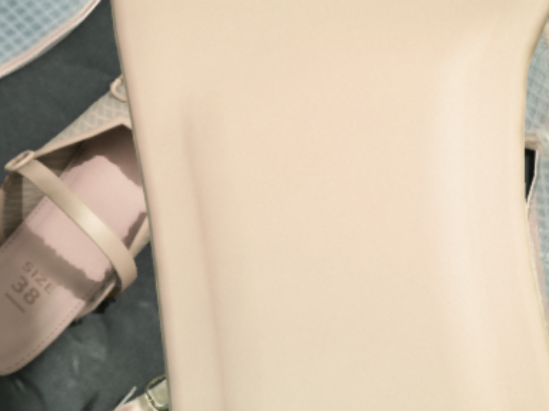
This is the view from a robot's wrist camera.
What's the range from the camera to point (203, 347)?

About 0.138 m

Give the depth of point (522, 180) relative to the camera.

About 0.138 m

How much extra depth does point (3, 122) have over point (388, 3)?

About 0.346 m

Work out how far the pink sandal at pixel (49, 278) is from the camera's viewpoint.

About 0.473 m

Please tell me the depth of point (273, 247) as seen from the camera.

About 0.137 m

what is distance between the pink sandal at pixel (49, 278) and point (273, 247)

About 0.363 m

